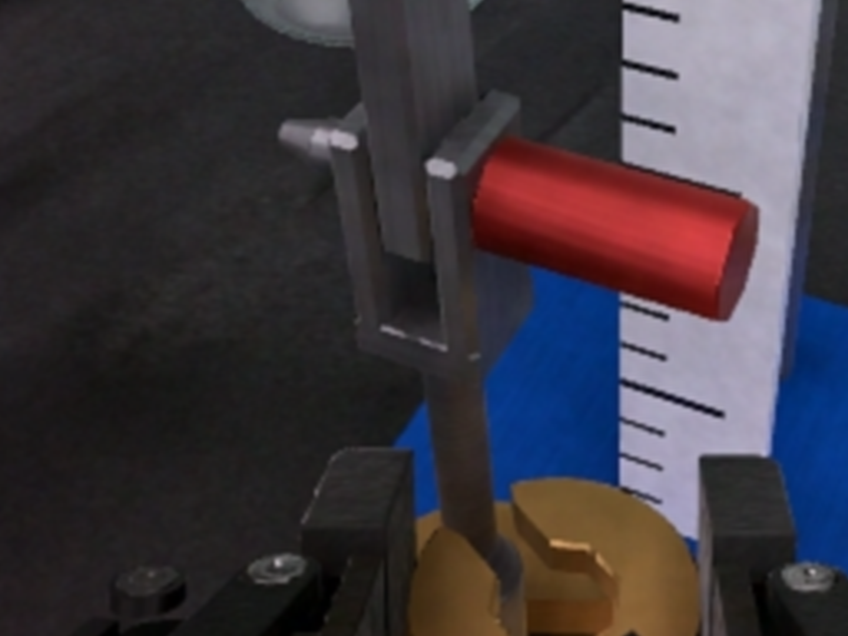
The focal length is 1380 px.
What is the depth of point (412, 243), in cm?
11.9
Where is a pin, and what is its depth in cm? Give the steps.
Location: (650, 223)
Edge pixels: (477, 188), (751, 266)
Span in pixels = √((751 - 477)² + (266 - 188)²) = 285 px
Real span ≈ 2.3 cm
Depth = focal length × real span / span in pixels = 1380 × 2.3 / 285 = 11.1 cm
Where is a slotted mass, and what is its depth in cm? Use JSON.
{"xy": [617, 525], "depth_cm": 14.0}
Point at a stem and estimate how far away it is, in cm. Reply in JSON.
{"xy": [478, 316], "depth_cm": 12.2}
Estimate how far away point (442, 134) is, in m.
0.115
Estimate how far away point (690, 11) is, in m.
0.194
